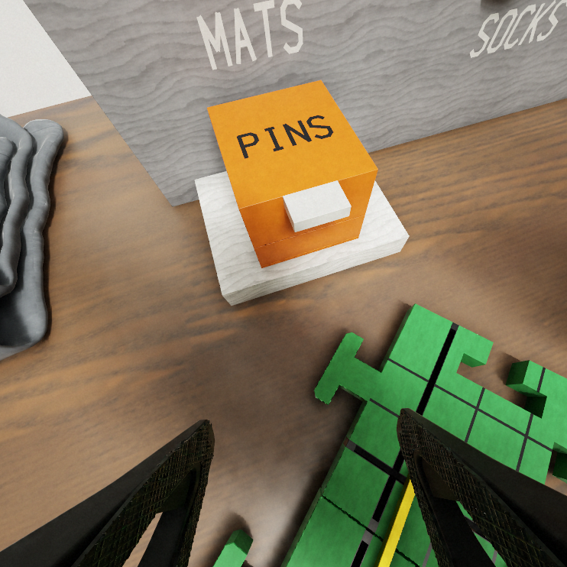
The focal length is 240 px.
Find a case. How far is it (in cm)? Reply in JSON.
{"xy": [320, 202], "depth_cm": 11.8}
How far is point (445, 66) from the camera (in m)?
0.189
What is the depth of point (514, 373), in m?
0.155
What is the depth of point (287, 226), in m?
0.141
